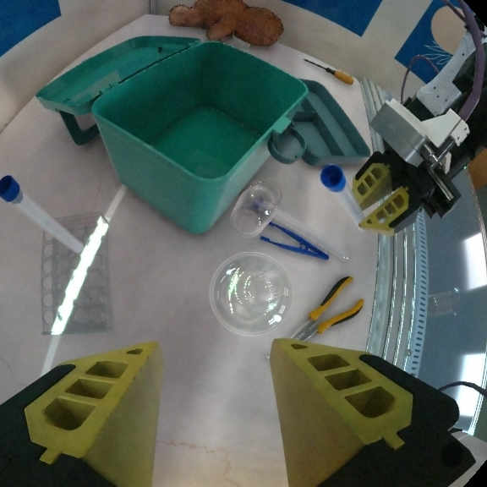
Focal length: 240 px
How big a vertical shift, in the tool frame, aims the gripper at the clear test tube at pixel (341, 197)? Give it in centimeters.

up: 4.7 centimetres

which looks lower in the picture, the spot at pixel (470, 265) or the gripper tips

the gripper tips

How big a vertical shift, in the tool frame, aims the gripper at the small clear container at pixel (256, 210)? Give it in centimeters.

up: 1.6 centimetres

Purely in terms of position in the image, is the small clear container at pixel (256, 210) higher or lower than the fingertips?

higher

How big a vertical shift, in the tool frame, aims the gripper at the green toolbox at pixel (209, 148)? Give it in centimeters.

up: 8.2 centimetres

